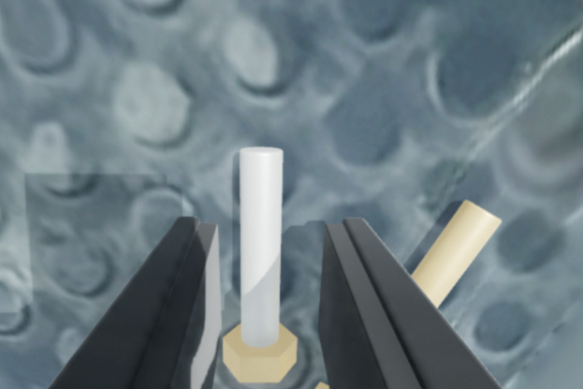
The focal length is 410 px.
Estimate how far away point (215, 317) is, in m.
0.07
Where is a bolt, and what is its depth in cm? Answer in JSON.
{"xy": [243, 351], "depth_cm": 8.3}
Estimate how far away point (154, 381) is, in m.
0.04
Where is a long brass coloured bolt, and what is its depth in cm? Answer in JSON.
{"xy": [469, 242], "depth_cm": 8.0}
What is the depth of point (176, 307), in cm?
4.6
